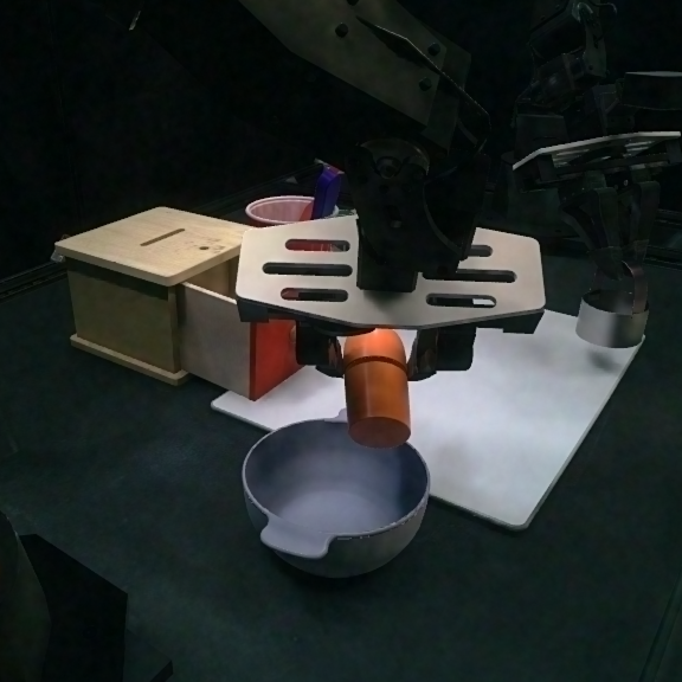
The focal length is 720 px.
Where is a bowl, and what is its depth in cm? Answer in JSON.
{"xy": [298, 497], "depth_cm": 51.0}
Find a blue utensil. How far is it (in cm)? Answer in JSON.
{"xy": [320, 211], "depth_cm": 73.5}
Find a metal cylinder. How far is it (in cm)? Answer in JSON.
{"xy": [604, 327], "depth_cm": 63.1}
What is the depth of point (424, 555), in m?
0.47
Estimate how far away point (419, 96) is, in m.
0.23
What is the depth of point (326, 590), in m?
0.44
